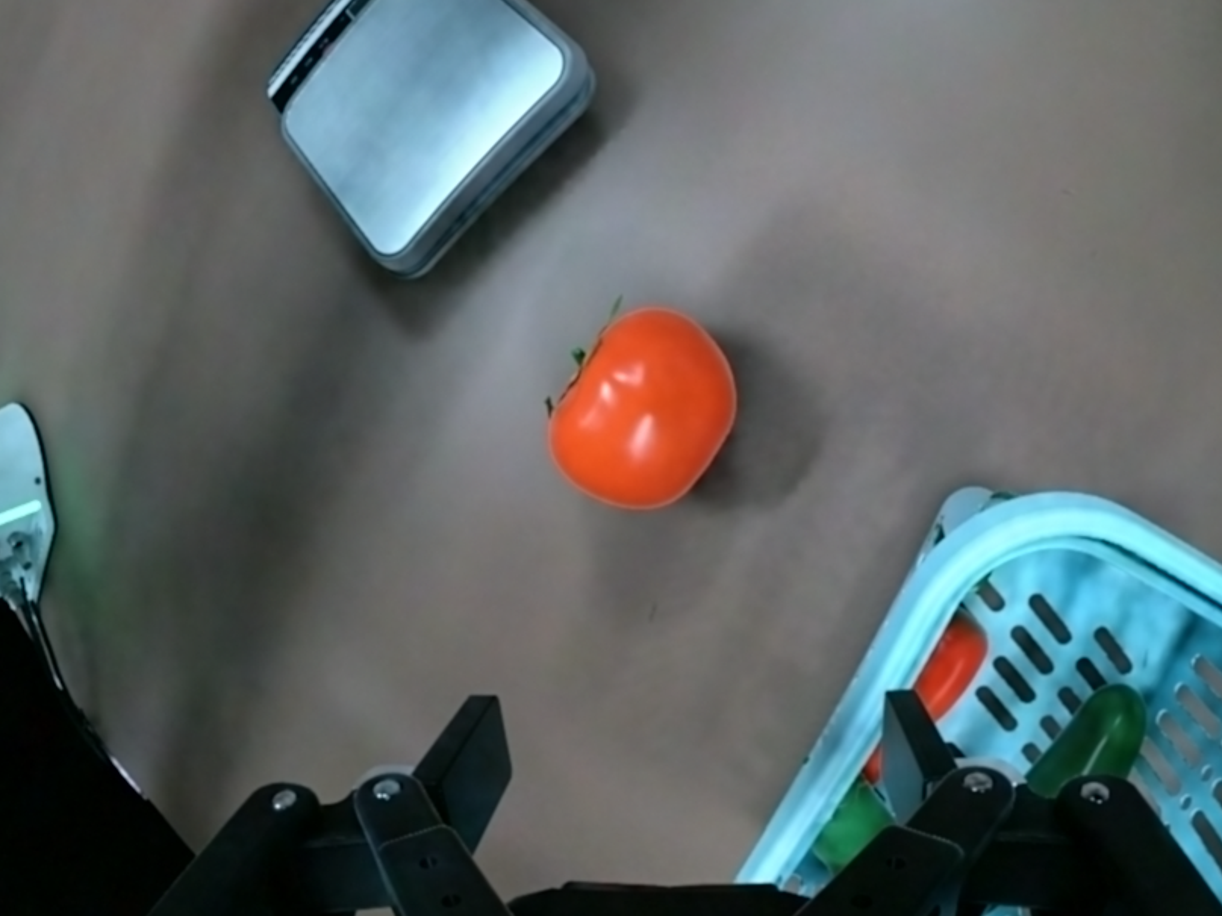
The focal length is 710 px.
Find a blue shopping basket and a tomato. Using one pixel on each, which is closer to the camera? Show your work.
Blue shopping basket: at (1121, 574), depth ~ 30.8 cm
Tomato: at (618, 412), depth ~ 24.7 cm
Depths: 24.7 < 30.8
Closer to the camera: tomato
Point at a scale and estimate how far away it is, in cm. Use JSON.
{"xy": [479, 99], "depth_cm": 27.4}
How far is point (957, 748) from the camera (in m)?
0.350
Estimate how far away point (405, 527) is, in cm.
38.3
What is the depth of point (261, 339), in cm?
37.4
